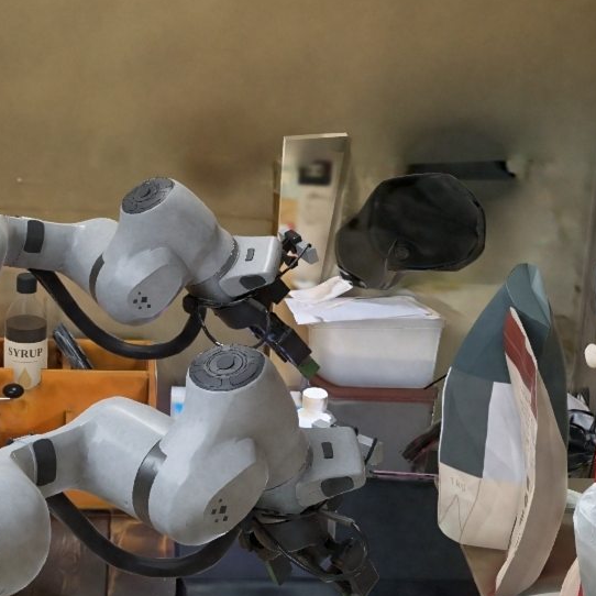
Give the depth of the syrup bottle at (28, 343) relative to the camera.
Approximately 2.74 meters
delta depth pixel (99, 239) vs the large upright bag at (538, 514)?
Approximately 0.53 meters
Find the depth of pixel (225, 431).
Approximately 1.72 meters
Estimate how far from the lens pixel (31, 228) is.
Approximately 2.39 meters
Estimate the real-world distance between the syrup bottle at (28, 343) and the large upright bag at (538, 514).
Approximately 1.06 meters
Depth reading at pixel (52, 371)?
Approximately 2.75 meters
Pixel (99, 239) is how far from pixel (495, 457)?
Approximately 0.65 meters
